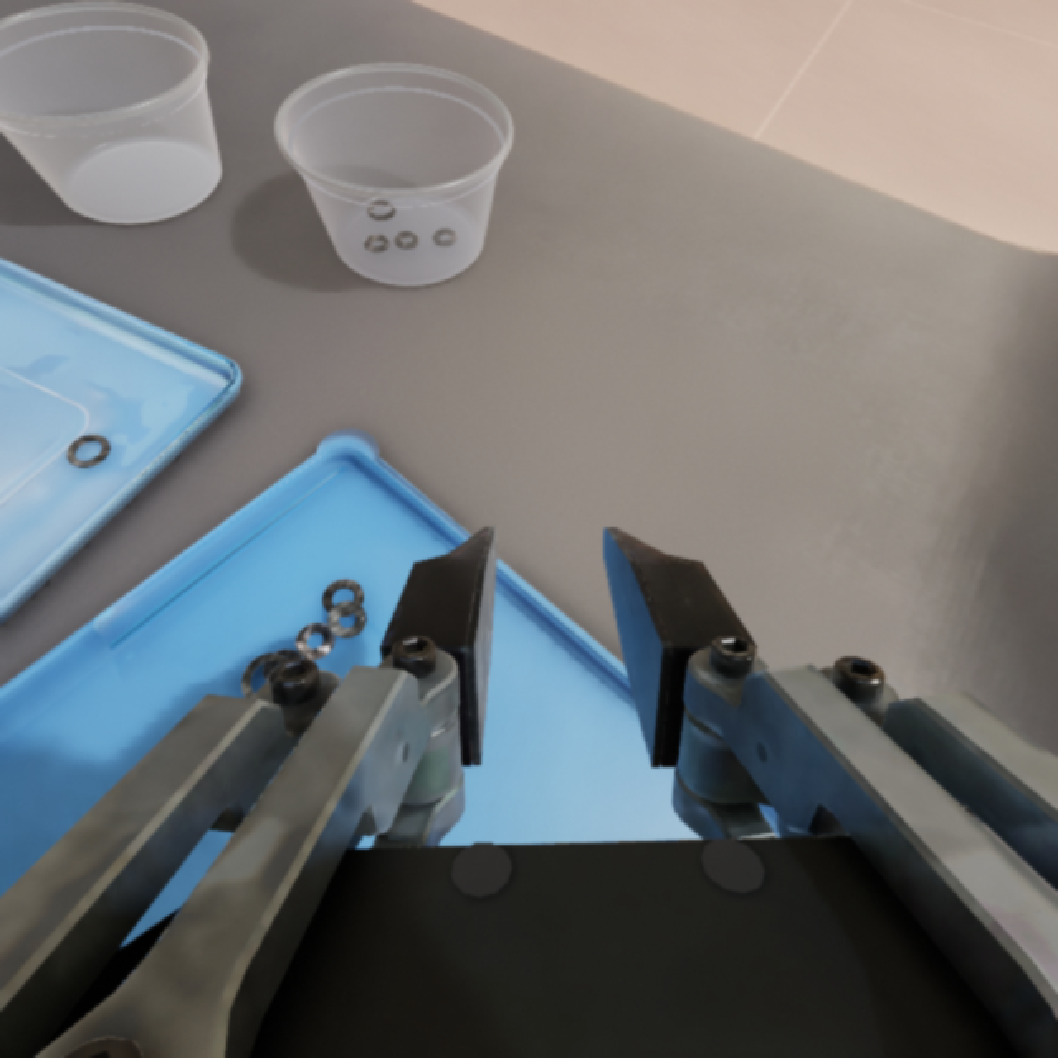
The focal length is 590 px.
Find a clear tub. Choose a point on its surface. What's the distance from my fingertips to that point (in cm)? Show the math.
Where the fingertips would meet: pixel (550, 537), depth ~ 13.7 cm
Clear tub: pixel (419, 219), depth ~ 28.8 cm
Forward = object depth - fingertip depth = 28.8 - 13.7 = 15.1 cm
Right of the fingertips ~ -5.9 cm
Down from the fingertips ~ -15.3 cm
Total distance = sqrt(forward**2 + right**2 + down**2) = sqrt(15.1**2 + (-5.9)**2 + (-15.3)**2) = 22.3 cm
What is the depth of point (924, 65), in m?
0.884
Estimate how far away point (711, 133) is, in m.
0.433
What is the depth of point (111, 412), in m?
0.274
